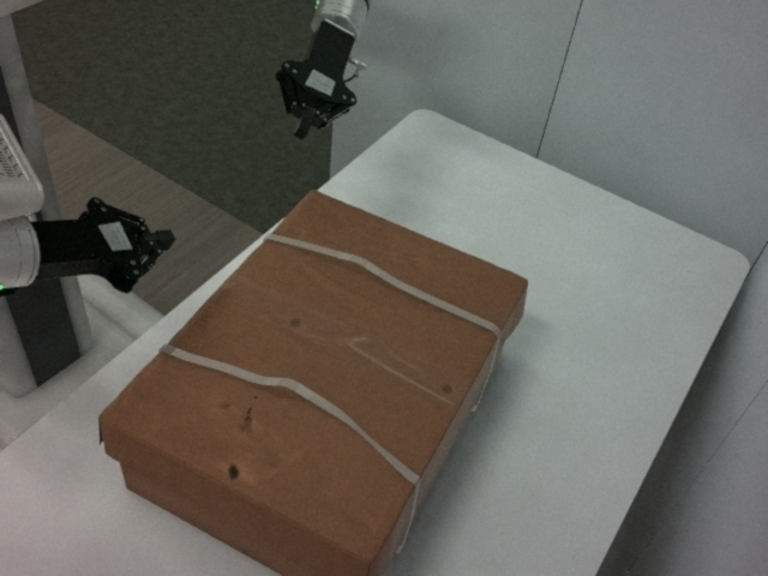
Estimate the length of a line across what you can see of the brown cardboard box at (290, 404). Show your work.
Physical span ~ 40.3 cm
Edge pixels: (219, 540), (388, 220)
Span in pixels = sqrt((388 - 219)**2 + (540 - 220)**2) = 362 px
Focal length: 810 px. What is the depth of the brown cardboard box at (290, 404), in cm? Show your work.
Depth = focal length * physical span / span in pixels = 810 * 40.3 / 362 = 90.2 cm
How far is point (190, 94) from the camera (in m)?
2.62
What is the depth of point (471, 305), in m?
0.90
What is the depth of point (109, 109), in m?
2.52
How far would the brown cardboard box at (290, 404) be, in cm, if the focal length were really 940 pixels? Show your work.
Depth = focal length * physical span / span in pixels = 940 * 40.3 / 362 = 104.6 cm
